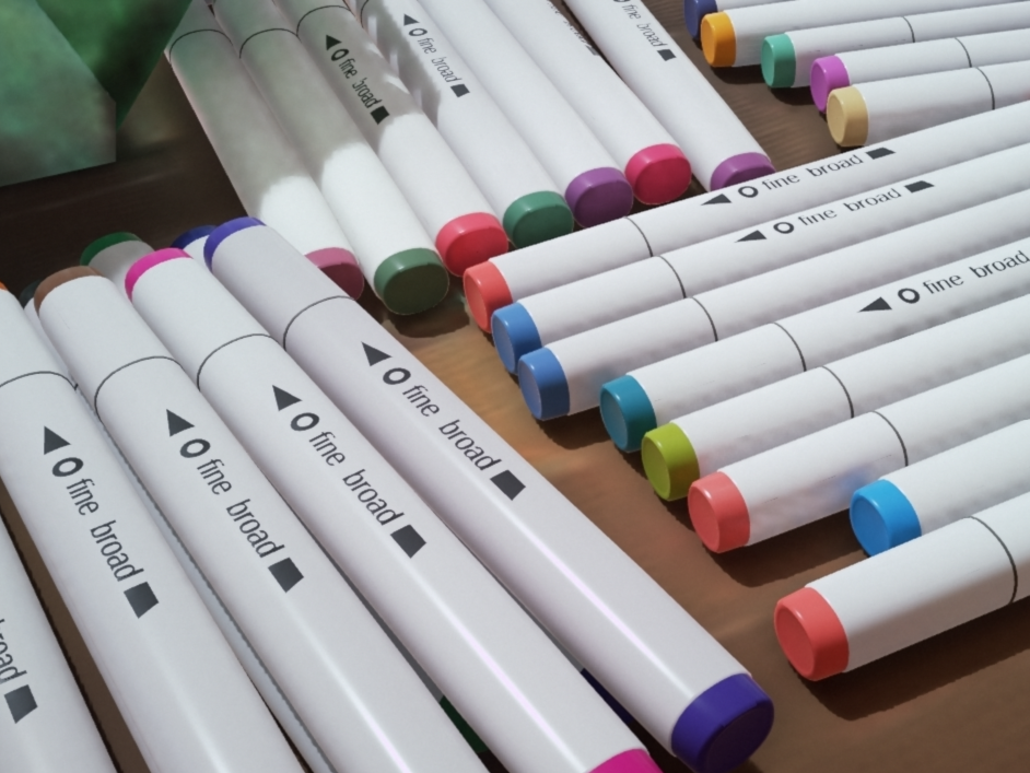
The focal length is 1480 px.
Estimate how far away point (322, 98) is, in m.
0.350
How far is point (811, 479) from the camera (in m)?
0.249
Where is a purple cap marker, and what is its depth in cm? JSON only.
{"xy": [617, 602], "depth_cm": 20.8}
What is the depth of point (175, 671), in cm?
19.9
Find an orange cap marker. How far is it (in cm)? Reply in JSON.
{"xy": [53, 436], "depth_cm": 23.6}
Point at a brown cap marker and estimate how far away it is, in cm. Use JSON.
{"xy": [337, 670], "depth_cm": 19.9}
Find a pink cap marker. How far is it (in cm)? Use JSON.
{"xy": [443, 612], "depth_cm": 20.7}
